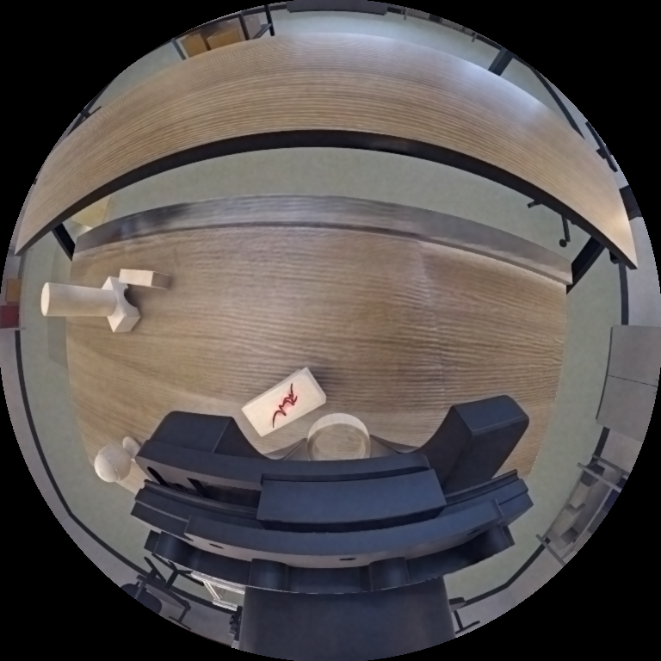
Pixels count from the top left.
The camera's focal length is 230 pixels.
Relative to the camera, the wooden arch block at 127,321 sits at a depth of 18.7 centimetres.
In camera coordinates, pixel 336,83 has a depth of 7.0 centimetres.
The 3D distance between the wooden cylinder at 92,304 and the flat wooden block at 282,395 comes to 21.7 centimetres.
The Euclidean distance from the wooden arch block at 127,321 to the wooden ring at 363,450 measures 27.1 centimetres.
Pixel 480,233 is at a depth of 19.0 centimetres.
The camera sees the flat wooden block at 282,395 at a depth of 16.0 centimetres.
